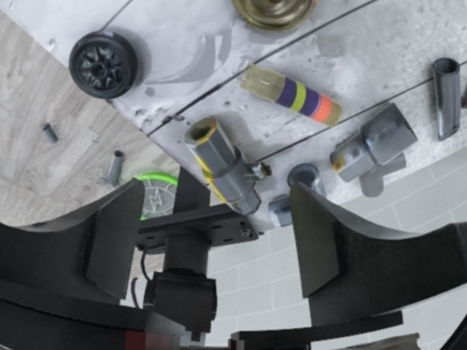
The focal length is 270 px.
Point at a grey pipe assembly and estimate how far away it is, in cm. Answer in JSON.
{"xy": [200, 142], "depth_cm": 20.8}
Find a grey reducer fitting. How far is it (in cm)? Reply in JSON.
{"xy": [355, 155], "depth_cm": 21.0}
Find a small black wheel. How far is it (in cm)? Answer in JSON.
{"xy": [111, 69], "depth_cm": 18.1}
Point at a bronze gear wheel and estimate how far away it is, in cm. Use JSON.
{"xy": [275, 10], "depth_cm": 15.0}
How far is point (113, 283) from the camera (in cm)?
10.8
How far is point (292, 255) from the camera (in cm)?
82.8
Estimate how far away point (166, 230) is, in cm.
37.1
